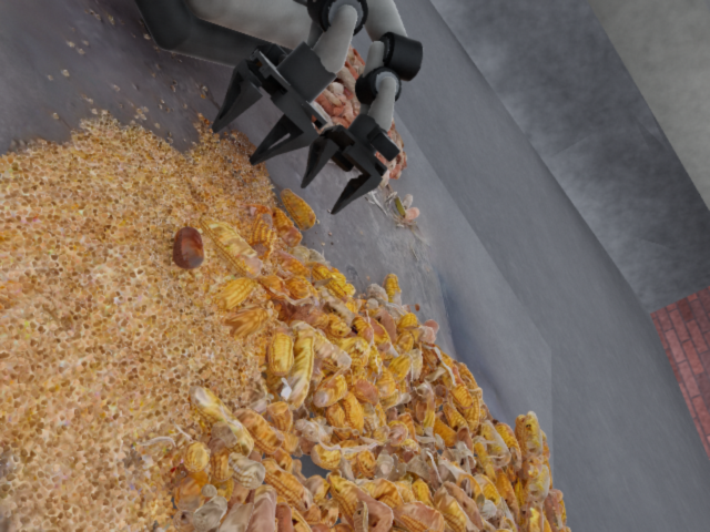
Query: i need the depth for point (316, 375)
A. 70.6 cm B. 114.3 cm
Result: B
Query: How far away does point (377, 131) sit from the point where this was shot?
A. 117.0 cm B. 182.8 cm
Result: A
Query: What's the range from the camera to the yellow corn ear seen at (241, 255)?
A. 29.4 cm B. 57.5 cm C. 112.5 cm
Result: C
Query: What's the camera depth reading for point (473, 432)?
A. 252.4 cm B. 150.3 cm C. 423.6 cm D. 89.6 cm
Result: B
Query: How far from point (198, 39) is the yellow corn ear seen at (241, 255)?
A. 35.8 cm B. 77.5 cm C. 52.7 cm
Result: A
